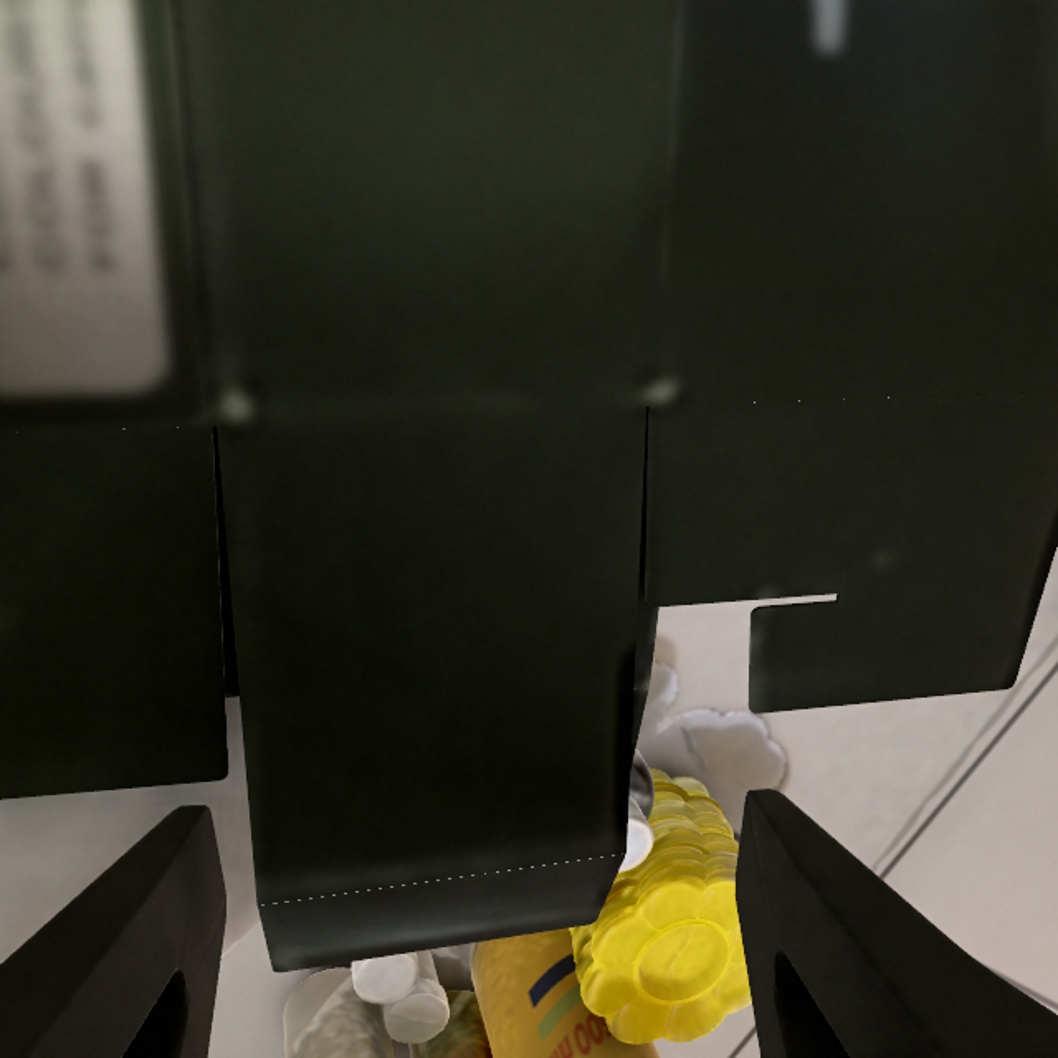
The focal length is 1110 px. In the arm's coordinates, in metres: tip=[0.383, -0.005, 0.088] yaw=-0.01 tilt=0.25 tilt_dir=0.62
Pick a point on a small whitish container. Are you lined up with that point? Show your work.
Small whitish container: at (400, 1019)
Spot straight below the gripper: (453, 757)
Gap right in the image ≈ 0.016 m (measured parallel to the ground, though from here the point appears left of the landing spot)
Gap up in the image ≈ -0.314 m
Image right, in the arm's axes = (cos(yaw), sin(yaw)) = (cos(-0.01), sin(-0.01)) = (1.000, -0.010)
Image up, in the arm's axes = (-sin(yaw), cos(yaw)) = (0.010, 1.000)
Move = gap right × image right + gap up × image up = 0.016 × (1.000, -0.010) + (-0.314) × (0.010, 1.000) = (0.013, -0.314) m
Target = tip + move = (0.383, -0.005) + (0.013, -0.314) = (0.396, -0.319) m
Distance to move = √(0.013² + (-0.314)²) = 0.314 m
Lined up (within 0.02 m)? 0.314 ≥ 0.02, so no
